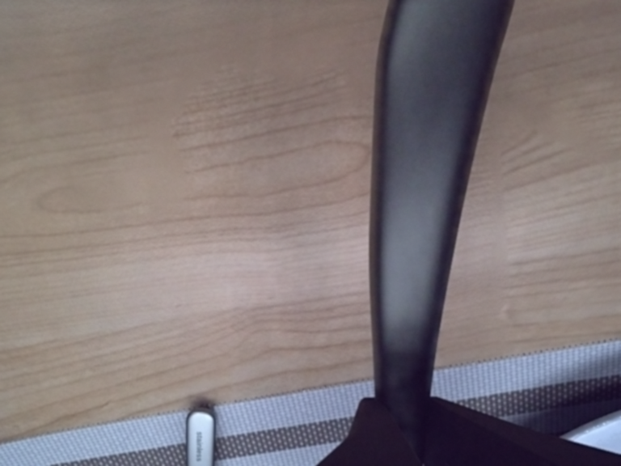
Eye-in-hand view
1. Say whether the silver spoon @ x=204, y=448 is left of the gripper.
yes
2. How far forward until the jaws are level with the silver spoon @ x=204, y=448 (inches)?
2.4in
